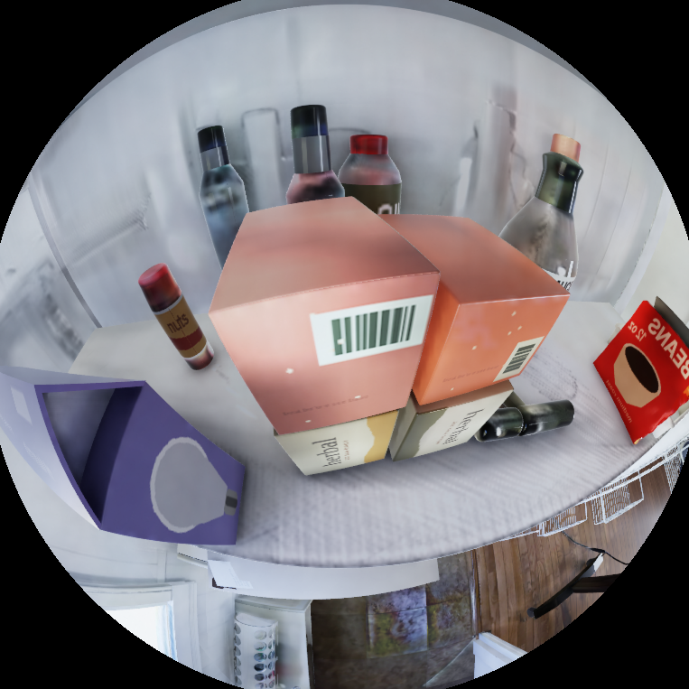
**Question:** what is distance between the bottle at (307, 125) and the purple box at (106, 470)
Report lengths in cm. A rough figure will do.
**Answer:** 21 cm.

**Question:** Distance of the tea box at (460, 423) from the lens, in cm? A rough figure will do.
**Answer:** 15 cm.

**Question:** How far do you reckon the red coffee bag at (624, 361) is from the tea box at (460, 423), in cm? A rough figure will do.
**Answer:** 28 cm.

**Question:** In this image, which is closer: the red coffee bag at (624, 361) or the salmon-pink box at (296, 340)?
**Answer:** The salmon-pink box.

**Question:** Say the depth of the purple box at (106, 470). Report lengths in cm. A rough figure will do.
**Answer:** 6 cm.

**Question:** How much distance separates the camera from the bottle at (307, 125), in cm? A rough figure will do.
**Answer:** 11 cm.

**Question:** Which has the larger depth value, the spot at pixel (498, 470) or the spot at pixel (335, 213)?
**Answer:** The spot at pixel (498, 470).

